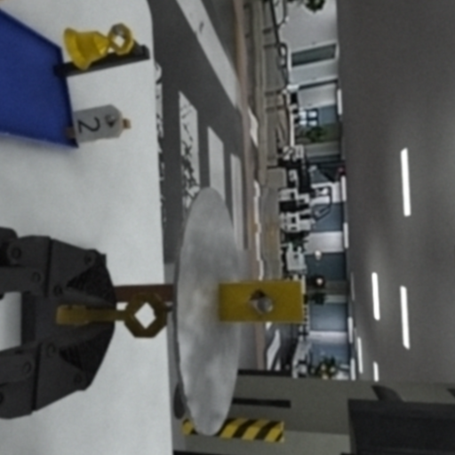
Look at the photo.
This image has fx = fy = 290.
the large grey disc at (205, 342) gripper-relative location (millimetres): 63 right; 18 down; 11 forward
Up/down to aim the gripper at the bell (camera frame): up
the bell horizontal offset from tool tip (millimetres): 58 left
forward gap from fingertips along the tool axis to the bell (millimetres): 57
